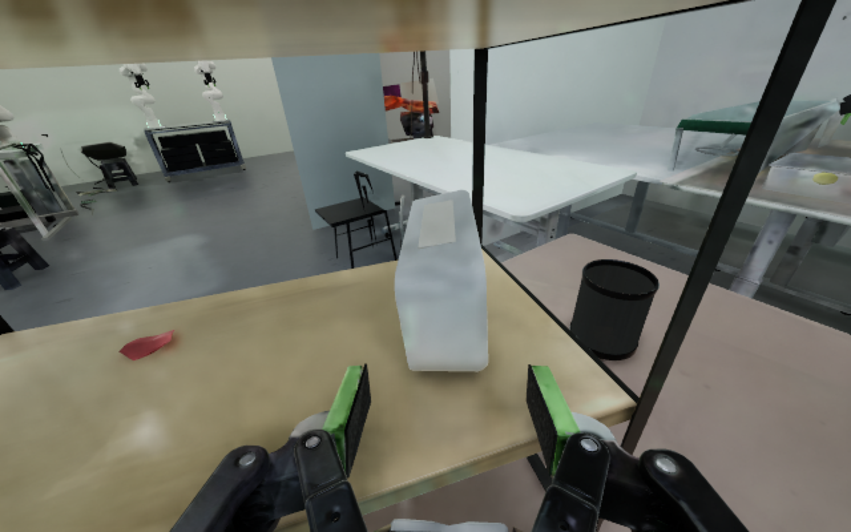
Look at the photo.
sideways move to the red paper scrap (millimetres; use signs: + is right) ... -207
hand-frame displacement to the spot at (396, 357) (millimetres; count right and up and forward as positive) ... (-31, -22, 43)
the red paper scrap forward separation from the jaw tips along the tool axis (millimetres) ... 45
